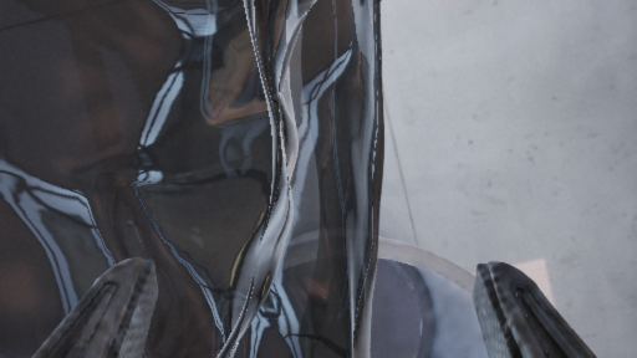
Could you tell me how far apart the surface at x=504, y=238 and the surface at x=428, y=339 really are, in m? Roughly is fine.
Answer:
0.12
Give the depth of the surface at x=90, y=323 relative to the camera. Report lengths in m. Roughly is fine.
Answer:
0.10
How far is the surface at x=524, y=30 away from the surface at x=594, y=183, in m? Roughly is fine.
Answer:
0.16
What's the distance from my viewpoint to the surface at x=529, y=54, in m? Roughly is fine.
Answer:
0.55
